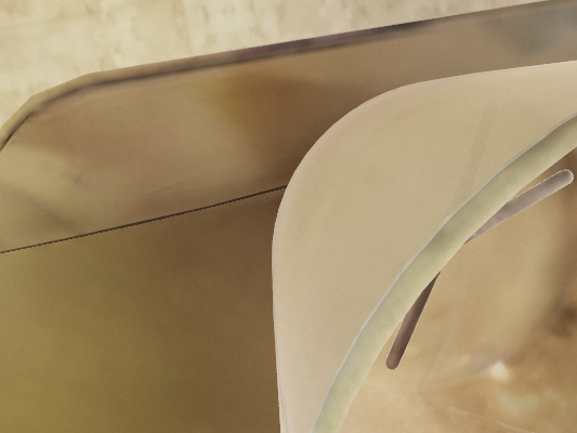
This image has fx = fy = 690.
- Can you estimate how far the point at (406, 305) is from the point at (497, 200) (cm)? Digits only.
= 1.6
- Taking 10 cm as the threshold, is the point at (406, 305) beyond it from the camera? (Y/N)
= N
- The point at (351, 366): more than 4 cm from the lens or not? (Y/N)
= Y
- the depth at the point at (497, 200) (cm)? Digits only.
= 8.0
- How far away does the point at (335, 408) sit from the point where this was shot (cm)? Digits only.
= 8.4
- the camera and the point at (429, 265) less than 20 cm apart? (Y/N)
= Y
